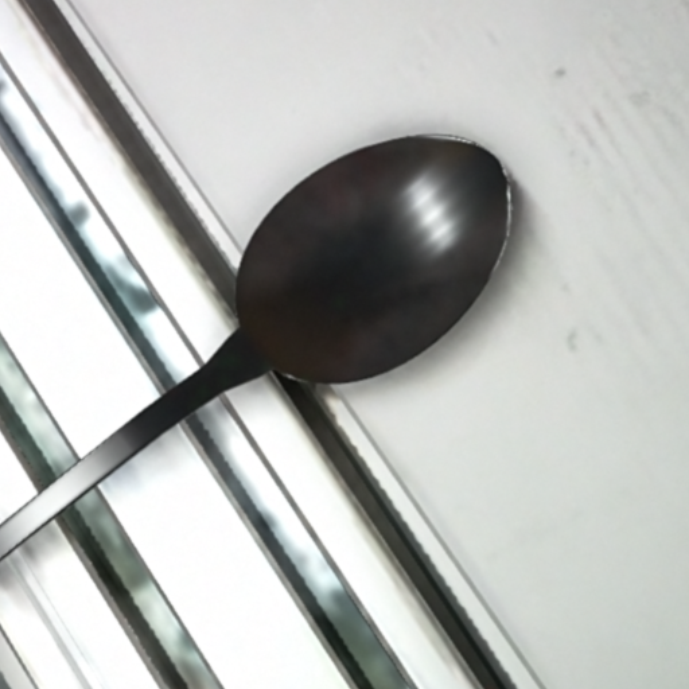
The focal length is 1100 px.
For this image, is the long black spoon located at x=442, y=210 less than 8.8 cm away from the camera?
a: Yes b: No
b
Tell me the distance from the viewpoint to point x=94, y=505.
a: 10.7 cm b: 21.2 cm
b
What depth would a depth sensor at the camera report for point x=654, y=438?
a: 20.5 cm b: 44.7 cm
a
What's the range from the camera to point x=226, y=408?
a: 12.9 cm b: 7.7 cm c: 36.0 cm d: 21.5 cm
d
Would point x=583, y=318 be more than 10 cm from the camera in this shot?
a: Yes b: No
a
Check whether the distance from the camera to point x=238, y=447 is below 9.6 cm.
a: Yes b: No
b
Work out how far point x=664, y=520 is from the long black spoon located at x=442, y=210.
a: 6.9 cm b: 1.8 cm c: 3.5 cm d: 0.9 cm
a
